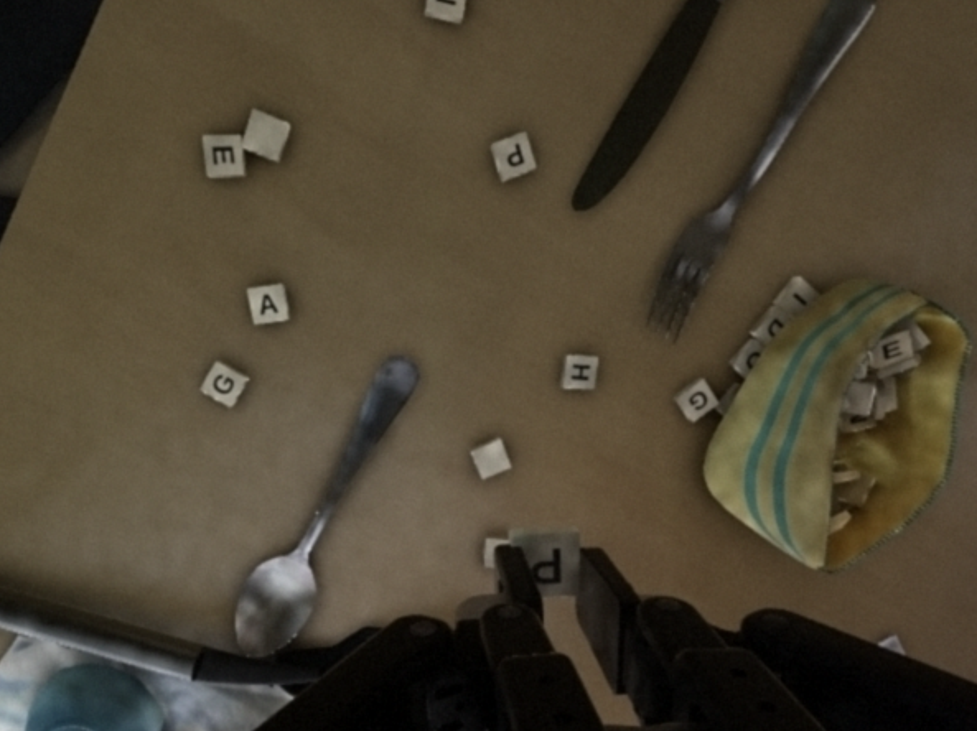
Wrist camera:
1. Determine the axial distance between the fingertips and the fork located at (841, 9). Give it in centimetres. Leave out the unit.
18.9
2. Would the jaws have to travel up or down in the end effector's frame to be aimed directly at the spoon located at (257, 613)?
down
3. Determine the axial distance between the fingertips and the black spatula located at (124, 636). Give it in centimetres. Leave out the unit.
14.4
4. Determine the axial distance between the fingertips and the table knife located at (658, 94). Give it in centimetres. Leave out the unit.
18.1
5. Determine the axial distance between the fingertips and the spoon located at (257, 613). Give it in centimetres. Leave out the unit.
17.0
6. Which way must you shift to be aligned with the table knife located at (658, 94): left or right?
right
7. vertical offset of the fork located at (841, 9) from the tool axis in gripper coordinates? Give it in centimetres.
up 23.2
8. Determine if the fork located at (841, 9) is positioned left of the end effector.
No
